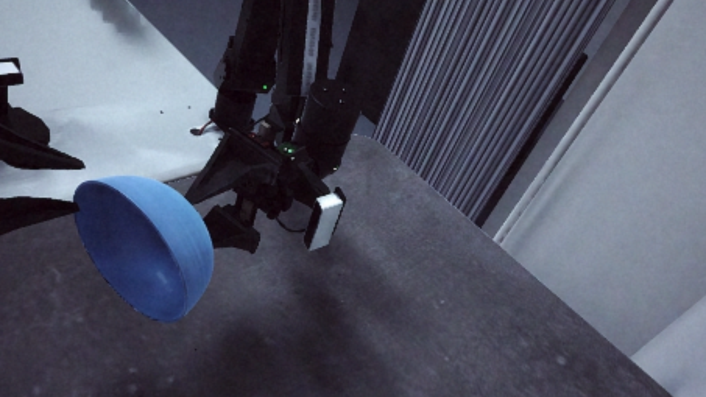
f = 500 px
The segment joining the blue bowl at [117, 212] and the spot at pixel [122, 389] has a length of 18.6 centimeters.
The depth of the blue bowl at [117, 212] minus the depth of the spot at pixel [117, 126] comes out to -32.7 centimeters.
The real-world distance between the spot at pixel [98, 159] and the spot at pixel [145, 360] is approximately 32.7 centimeters.
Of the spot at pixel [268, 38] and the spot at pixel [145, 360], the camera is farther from the spot at pixel [268, 38].
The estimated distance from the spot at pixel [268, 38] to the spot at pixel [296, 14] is 17.3 centimeters.
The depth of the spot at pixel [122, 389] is 51.3 centimeters.
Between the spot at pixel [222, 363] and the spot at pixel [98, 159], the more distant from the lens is the spot at pixel [98, 159].
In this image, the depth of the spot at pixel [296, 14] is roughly 57.5 centimeters.
